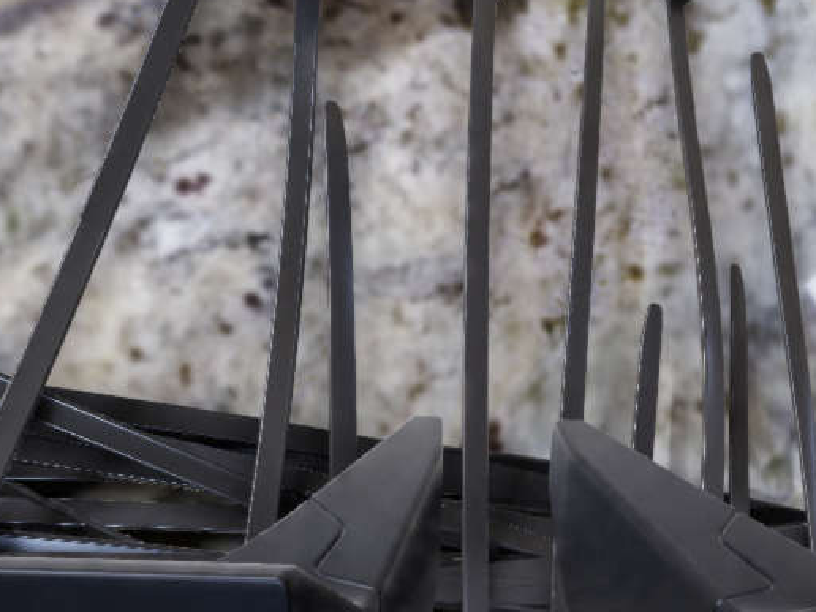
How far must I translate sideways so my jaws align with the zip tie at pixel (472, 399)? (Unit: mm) left 2
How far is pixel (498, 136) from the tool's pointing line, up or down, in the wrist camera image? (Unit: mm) up 36
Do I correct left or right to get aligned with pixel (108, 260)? left
